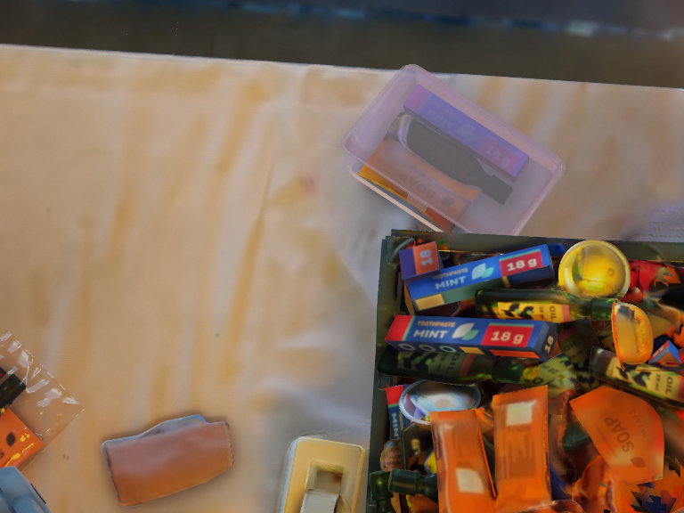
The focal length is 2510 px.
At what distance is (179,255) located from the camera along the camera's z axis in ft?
7.149

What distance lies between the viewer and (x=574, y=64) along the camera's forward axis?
2885 mm

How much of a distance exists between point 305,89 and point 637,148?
29.4 centimetres

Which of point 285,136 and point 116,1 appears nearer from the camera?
point 285,136

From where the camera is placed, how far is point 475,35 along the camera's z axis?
9.533ft

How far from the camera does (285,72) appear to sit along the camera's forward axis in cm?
220.3

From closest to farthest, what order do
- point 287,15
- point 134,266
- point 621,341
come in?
point 621,341
point 134,266
point 287,15

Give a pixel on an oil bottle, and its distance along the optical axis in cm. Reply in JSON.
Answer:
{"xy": [674, 393], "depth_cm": 186.9}

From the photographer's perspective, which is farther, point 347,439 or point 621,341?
point 347,439

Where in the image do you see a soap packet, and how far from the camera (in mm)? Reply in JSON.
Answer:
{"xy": [523, 420], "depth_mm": 1871}

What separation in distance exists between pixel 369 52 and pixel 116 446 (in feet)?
2.964

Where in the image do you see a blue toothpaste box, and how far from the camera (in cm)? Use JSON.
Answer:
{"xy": [450, 336], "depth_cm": 190.3}

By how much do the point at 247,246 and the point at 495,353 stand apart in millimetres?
350

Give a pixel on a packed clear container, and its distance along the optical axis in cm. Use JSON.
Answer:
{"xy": [399, 145], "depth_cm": 210.1}

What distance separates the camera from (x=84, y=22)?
2963 millimetres

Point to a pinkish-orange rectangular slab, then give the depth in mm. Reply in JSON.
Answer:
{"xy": [131, 474], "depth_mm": 2128}

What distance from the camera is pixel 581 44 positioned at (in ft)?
9.477

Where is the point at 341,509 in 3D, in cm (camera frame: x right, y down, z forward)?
(0.0, 20.6, 203.5)

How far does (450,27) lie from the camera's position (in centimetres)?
291.1

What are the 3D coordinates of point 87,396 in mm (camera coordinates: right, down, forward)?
(-219, 121, 2161)

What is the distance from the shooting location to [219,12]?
2.948 metres

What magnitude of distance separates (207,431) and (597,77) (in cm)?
92.0
